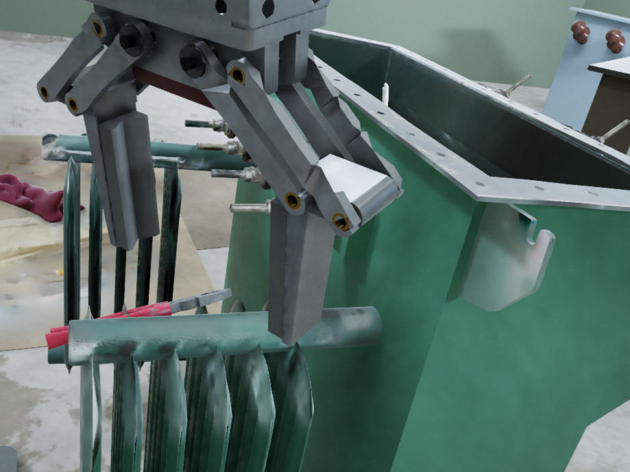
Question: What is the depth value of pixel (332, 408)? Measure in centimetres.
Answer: 87.1

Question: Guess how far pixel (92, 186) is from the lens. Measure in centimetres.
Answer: 103.9

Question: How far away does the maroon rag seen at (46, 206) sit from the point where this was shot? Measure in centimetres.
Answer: 206.2

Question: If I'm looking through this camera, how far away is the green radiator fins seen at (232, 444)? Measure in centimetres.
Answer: 75.4

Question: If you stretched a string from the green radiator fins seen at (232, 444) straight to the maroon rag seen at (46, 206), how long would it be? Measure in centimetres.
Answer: 157.1

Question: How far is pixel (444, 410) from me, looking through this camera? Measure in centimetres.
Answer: 69.8

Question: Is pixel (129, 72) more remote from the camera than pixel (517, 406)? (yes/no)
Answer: No.

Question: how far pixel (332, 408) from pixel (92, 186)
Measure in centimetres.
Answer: 54.3

